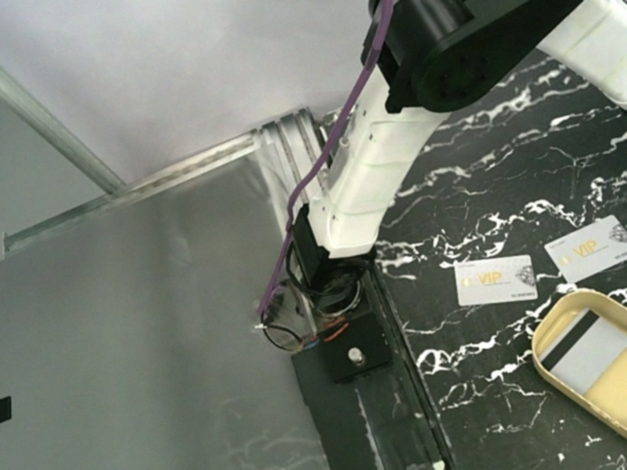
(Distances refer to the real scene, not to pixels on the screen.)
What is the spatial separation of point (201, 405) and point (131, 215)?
0.315 m

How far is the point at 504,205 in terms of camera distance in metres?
0.713

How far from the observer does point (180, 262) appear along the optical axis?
80.7 centimetres

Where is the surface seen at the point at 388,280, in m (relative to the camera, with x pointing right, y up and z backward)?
(0.091, -0.055, -0.711)

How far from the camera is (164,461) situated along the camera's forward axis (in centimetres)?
68.7

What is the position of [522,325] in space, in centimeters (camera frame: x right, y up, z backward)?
(23.1, -9.9, -64.4)

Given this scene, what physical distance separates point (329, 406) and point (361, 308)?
0.117 meters

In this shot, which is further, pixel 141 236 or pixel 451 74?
pixel 141 236

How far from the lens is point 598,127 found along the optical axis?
72.5 centimetres

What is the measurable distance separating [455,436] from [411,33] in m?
0.423

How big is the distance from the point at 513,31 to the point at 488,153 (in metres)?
0.404

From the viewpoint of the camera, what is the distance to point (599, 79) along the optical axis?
0.462 metres

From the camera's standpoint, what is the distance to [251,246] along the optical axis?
0.787 m

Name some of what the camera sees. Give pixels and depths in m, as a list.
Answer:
- beige open box (606,392): 0.590 m
- vip card (589,245): 0.662 m

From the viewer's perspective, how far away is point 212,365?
72.5 centimetres

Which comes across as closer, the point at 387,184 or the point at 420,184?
the point at 387,184

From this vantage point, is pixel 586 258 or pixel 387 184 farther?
pixel 586 258

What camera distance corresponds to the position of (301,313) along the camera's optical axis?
2.394 feet
